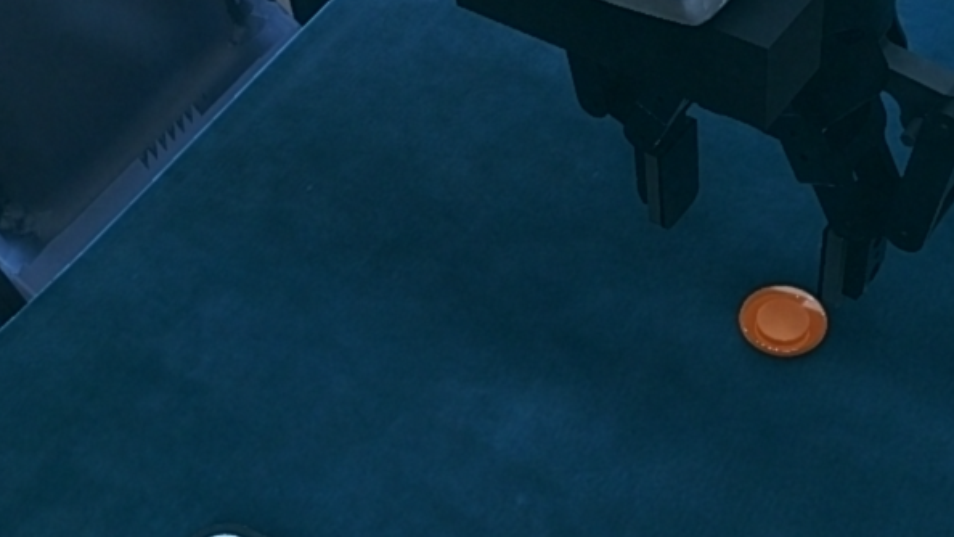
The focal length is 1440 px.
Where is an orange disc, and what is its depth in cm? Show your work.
Location: (773, 319)
Endpoints: (739, 321), (826, 321)
Apparent span = 826 - 739 = 87 px
True span ≈ 3.0 cm
Distance from the camera = focal length × true span / apparent span = 1440 × 3.0 / 87 = 49.7 cm
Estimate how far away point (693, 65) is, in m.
0.327
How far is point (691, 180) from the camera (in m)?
0.500
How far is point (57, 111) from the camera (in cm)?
75.5
